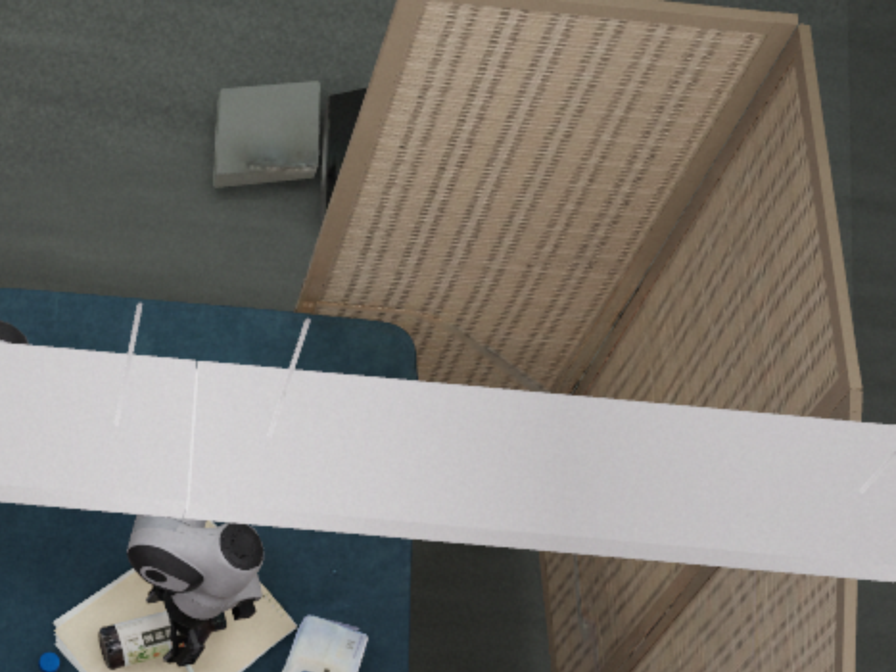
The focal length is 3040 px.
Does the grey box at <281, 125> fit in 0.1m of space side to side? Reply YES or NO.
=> NO
